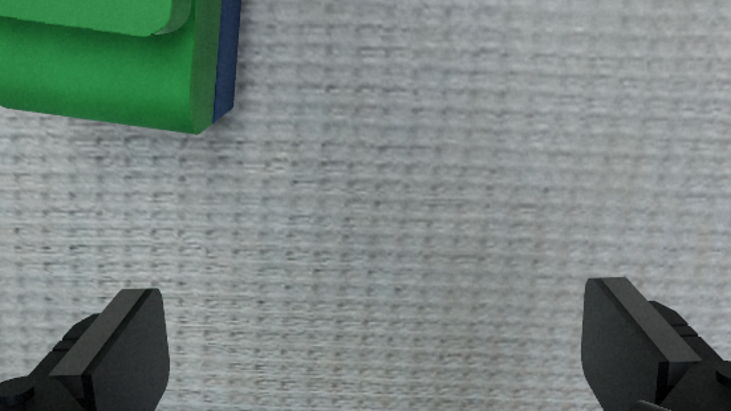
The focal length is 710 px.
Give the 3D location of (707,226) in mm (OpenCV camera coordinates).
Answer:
(146, 9, 304)

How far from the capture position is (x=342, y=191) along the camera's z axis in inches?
11.90

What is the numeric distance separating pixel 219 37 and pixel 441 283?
141 millimetres

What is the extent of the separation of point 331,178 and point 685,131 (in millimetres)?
147

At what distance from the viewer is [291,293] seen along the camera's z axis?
316 mm

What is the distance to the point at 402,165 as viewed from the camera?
0.299 m

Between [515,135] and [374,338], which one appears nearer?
[515,135]

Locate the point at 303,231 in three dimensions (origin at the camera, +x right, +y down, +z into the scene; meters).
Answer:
(-0.027, 0.011, 0.307)

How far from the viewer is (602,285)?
13.5 centimetres

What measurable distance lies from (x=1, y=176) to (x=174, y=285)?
3.36 inches

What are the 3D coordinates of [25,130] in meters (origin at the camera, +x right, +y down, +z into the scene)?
(-0.141, -0.031, 0.297)

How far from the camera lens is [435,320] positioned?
31.8cm

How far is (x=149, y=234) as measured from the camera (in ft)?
1.013

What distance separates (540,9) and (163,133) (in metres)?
0.160

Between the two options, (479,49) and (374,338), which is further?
(374,338)

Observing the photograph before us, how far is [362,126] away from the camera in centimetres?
29.4

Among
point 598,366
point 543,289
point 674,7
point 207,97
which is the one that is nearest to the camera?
point 598,366

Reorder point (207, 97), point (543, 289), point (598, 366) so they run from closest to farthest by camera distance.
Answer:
1. point (598, 366)
2. point (207, 97)
3. point (543, 289)

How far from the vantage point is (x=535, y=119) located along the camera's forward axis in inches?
11.51

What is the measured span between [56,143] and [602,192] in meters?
0.230

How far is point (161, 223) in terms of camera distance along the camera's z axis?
307mm

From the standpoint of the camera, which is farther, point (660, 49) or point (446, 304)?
point (446, 304)
